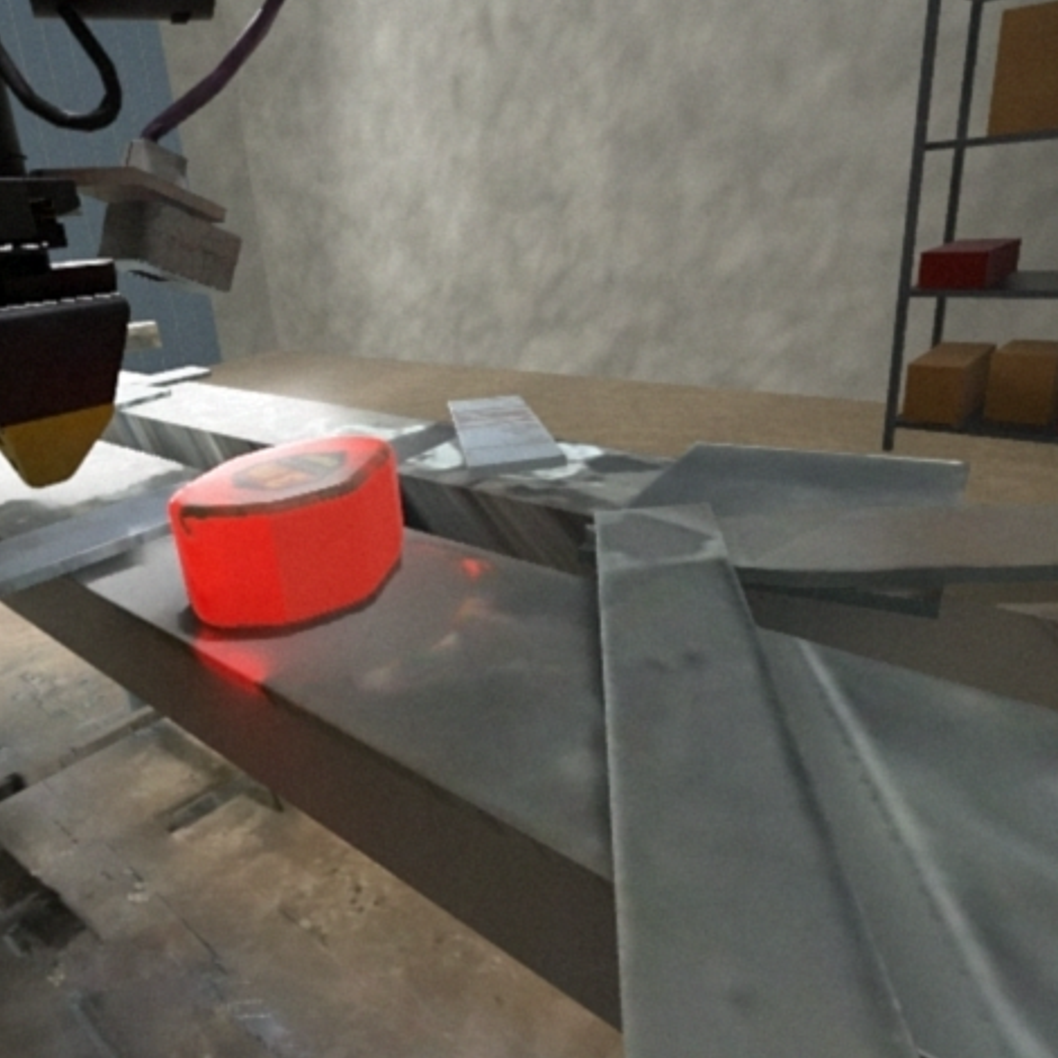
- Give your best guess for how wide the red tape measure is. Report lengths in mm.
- ~69 mm.
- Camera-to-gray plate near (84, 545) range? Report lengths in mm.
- ~300 mm.
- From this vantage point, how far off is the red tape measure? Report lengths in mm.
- ~228 mm.
